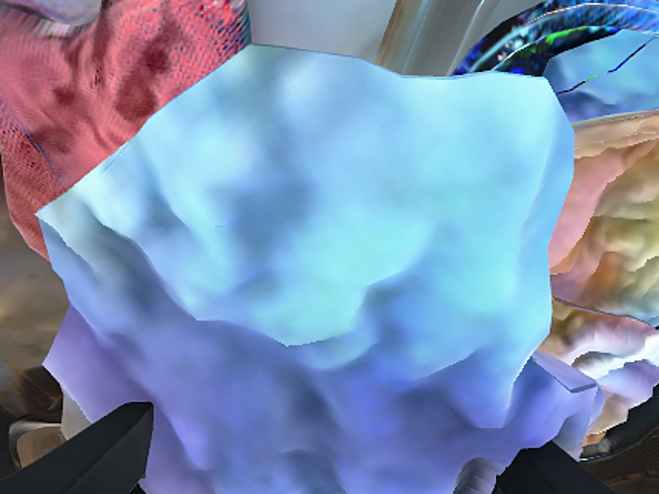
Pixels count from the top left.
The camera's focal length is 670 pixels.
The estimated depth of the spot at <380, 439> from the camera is 8.5 cm.
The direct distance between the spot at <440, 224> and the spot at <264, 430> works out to 4.4 cm.
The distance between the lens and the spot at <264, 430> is 9.2 cm.
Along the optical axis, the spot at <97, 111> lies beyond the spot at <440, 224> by 17.5 cm.
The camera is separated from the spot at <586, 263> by 20.4 cm.
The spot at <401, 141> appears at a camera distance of 6.1 cm.
